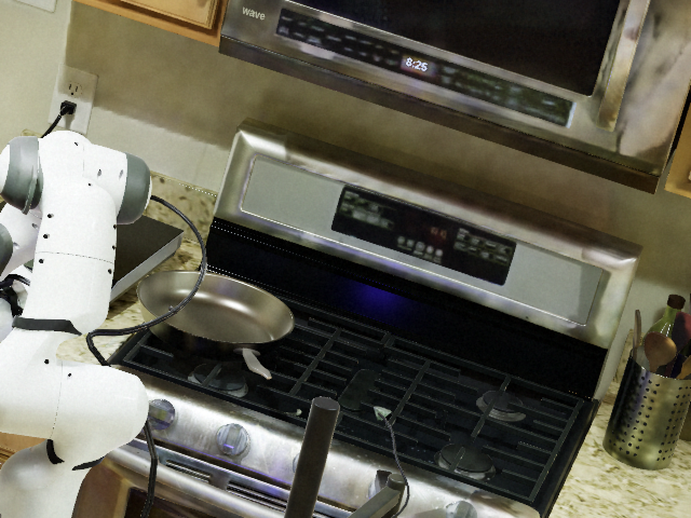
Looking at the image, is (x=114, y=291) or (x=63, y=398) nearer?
(x=63, y=398)

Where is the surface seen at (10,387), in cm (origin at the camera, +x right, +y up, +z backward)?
(-45.1, -17.4, -348.1)

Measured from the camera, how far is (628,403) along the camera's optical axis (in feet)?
14.122

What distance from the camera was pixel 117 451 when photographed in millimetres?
4122

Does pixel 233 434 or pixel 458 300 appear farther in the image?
pixel 458 300

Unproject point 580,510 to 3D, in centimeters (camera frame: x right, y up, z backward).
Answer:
(37.6, -40.3, -413.9)

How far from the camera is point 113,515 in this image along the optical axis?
4.191 metres

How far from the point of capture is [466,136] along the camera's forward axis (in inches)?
180.08

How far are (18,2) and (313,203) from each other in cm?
68.2

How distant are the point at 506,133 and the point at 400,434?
0.515m

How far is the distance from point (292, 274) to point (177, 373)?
37.6 centimetres

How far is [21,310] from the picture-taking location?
3940 millimetres

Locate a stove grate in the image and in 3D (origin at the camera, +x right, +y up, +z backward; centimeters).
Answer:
(416, 384), at (11.9, -21.2, -436.5)

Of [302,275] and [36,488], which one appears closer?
[36,488]

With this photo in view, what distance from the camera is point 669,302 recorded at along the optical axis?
4.492 meters

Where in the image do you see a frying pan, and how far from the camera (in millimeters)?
(225, 318), 4415 millimeters

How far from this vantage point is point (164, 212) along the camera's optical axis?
187.21 inches

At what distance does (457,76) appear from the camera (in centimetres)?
411.4

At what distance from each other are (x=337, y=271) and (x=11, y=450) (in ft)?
2.254

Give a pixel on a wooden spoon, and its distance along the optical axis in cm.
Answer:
(659,349), 424.3 cm
